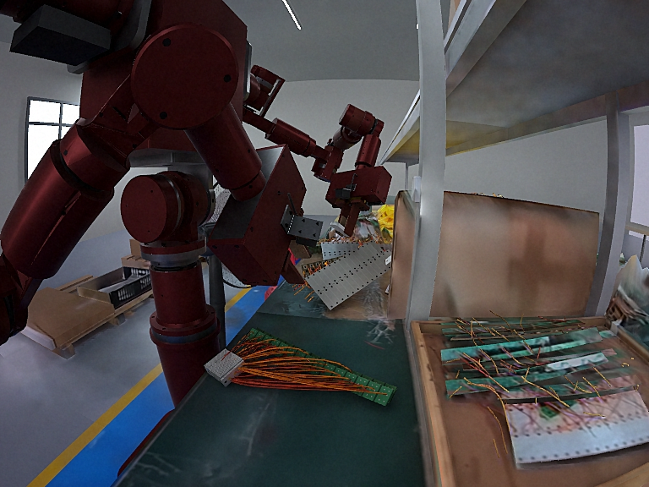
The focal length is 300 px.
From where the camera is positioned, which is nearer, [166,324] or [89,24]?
[89,24]

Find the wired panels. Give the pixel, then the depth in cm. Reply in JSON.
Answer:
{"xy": [579, 439], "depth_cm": 20.8}

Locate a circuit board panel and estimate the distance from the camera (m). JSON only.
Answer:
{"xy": [346, 286], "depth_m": 0.663}

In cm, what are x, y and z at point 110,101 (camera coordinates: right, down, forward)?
(-13.9, -9.2, 14.6)

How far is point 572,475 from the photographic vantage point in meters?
0.17

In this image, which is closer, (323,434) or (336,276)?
(323,434)

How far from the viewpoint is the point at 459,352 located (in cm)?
39.0

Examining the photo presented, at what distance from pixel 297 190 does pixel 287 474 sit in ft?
1.04

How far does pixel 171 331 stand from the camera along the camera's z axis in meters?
0.47

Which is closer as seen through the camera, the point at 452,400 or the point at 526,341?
the point at 452,400

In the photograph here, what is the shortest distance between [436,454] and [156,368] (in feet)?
5.35

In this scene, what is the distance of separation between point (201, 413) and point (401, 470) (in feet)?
0.81

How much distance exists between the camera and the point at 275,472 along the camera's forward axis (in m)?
0.24

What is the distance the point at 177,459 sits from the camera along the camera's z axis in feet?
0.78

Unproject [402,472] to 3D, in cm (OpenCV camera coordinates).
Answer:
(8.0, 23.4, 24.0)

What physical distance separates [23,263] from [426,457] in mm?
413

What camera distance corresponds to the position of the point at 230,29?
0.46m

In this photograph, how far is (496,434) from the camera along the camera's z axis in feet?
0.87

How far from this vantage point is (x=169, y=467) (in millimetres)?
225
